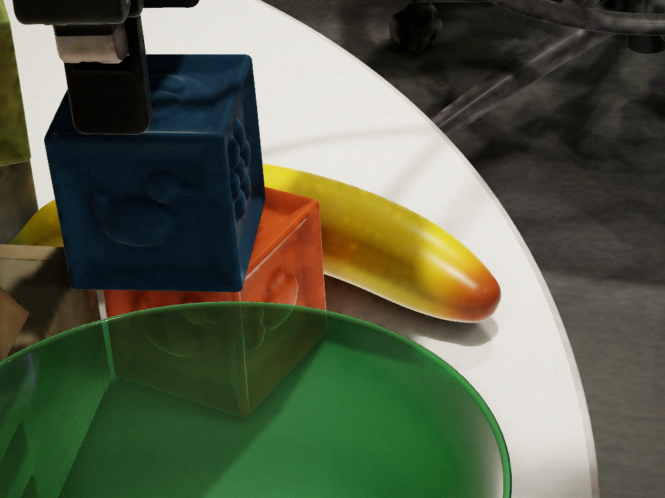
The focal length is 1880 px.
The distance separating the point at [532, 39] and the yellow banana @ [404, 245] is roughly 1.806 m.
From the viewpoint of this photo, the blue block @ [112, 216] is 0.564 m away.
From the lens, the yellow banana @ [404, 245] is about 0.636 m away.
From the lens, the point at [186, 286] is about 0.575 m away.
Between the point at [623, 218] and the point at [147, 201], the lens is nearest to the point at [147, 201].
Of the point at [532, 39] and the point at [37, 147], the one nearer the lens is the point at [37, 147].
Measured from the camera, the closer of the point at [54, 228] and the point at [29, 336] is the point at [29, 336].
